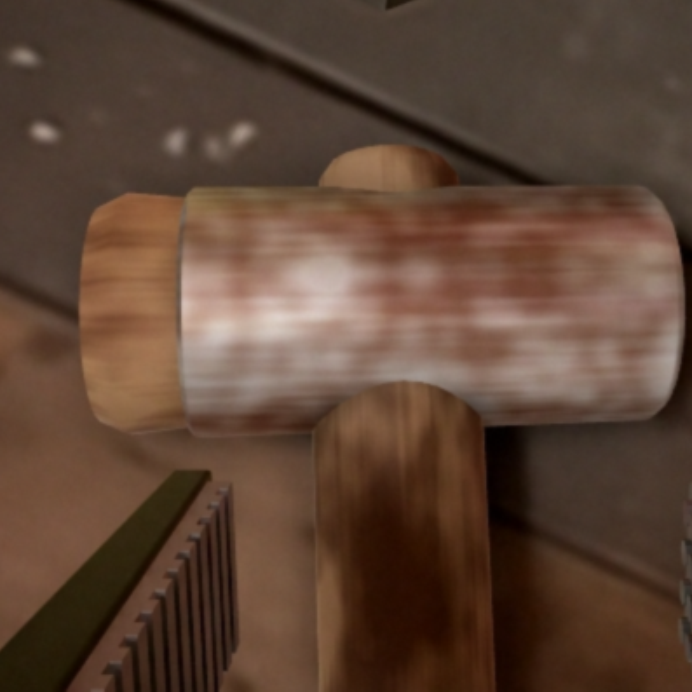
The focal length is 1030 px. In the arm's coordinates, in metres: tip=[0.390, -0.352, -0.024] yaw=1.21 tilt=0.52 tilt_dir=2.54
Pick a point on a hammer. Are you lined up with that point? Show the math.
Hammer: pixel (203, 295)
Spot straight below the gripper: (426, 567)
Gap right in the image ≈ -0.039 m
Gap up in the image ≈ 0.043 m
Image right, in the arm's axes = (cos(yaw), sin(yaw)) = (cos(1.21), sin(1.21)) = (0.353, 0.936)
Image up, in the arm's axes = (-sin(yaw), cos(yaw)) = (-0.936, 0.353)
Move = gap right · image right + gap up · image up = -0.039 · (0.353, 0.936) + 0.043 · (-0.936, 0.353) = (-0.054, -0.021) m
Goal = tip + move = (0.390, -0.352) + (-0.054, -0.021) = (0.336, -0.373) m
Length of the move = √((-0.054)² + (-0.021)²) = 0.058 m
Lined up (within 0.02 m)? 0.058 ≥ 0.02, so no
